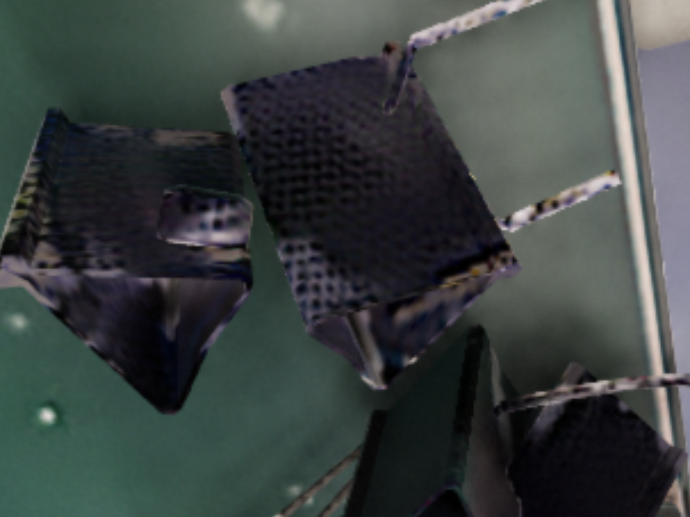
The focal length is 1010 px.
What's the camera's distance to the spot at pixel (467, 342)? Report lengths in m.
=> 0.193 m
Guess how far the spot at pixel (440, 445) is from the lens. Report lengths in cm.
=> 16.9 cm
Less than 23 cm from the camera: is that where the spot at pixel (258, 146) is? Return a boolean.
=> true
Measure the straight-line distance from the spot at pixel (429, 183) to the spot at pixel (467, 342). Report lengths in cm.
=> 4.8 cm
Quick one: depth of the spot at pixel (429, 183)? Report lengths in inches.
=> 6.1 in
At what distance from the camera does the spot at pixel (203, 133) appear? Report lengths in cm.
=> 17.6 cm
